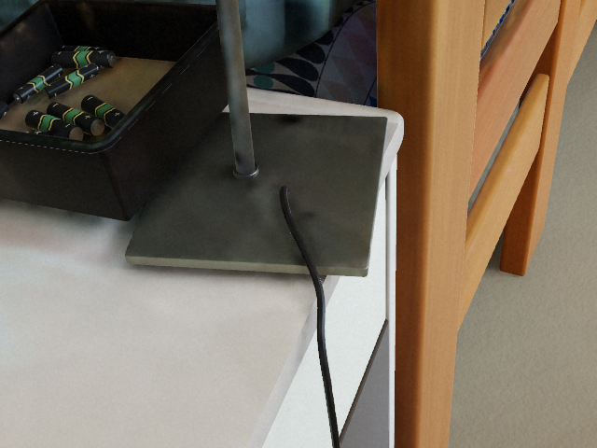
the point at [5, 330]-the large battery at [80, 58] closer to camera: point at [5, 330]
depth order the point at [295, 20] vs the point at [592, 157] - farther: point at [592, 157]
measured depth of the point at [579, 270] (centimetres): 147
deeper object, the point at [437, 42] vs the point at [489, 324]: point at [489, 324]
camera-to-point at [168, 37] distance (centimetres): 65
dist the point at [295, 20] to the large battery at [80, 58] (centimetres): 17
distance between the point at [489, 324] and the point at [168, 37] (centimetres): 89
